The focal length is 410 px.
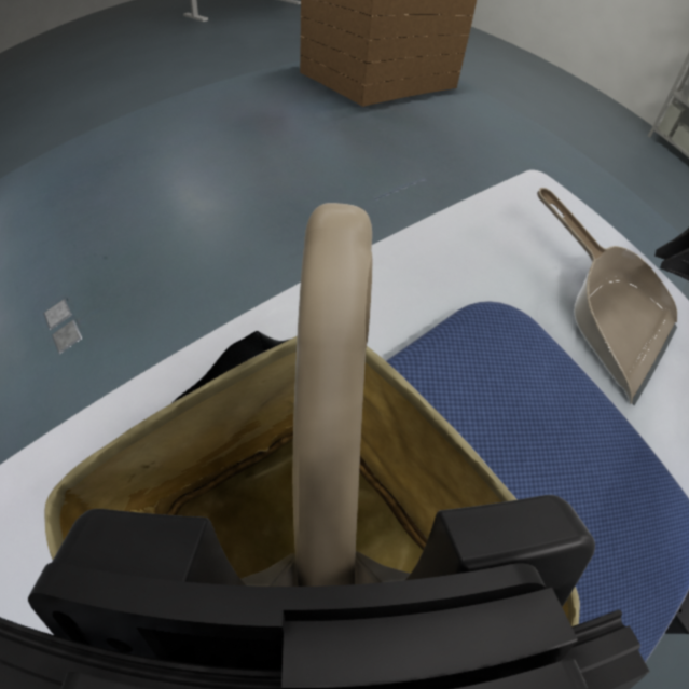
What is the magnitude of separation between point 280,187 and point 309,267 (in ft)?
5.777

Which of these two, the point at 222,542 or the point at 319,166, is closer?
the point at 222,542

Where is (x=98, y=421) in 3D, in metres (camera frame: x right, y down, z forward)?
(-0.270, 0.084, 0.390)

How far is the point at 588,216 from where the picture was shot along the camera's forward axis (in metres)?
0.653

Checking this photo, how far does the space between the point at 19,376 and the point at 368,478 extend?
1.429 metres

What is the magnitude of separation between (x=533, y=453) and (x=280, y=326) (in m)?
0.308

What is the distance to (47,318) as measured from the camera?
50.00 inches

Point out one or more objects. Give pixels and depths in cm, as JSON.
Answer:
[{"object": "beige brush", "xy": [338, 446], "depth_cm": 11.8}, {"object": "beige dustpan", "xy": [636, 317], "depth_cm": 52.8}]

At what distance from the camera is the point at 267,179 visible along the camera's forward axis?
5.733ft

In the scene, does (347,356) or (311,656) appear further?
(347,356)

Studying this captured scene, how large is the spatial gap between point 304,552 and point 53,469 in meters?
0.391

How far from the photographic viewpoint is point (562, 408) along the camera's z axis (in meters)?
0.390

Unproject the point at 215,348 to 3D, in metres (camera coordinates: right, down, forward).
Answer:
(-0.147, 0.005, 0.449)

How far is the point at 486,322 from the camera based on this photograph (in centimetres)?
44.0

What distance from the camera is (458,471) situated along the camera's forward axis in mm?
235

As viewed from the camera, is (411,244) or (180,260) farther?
(180,260)

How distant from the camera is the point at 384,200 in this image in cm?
171.8

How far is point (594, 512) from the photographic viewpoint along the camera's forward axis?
0.331m
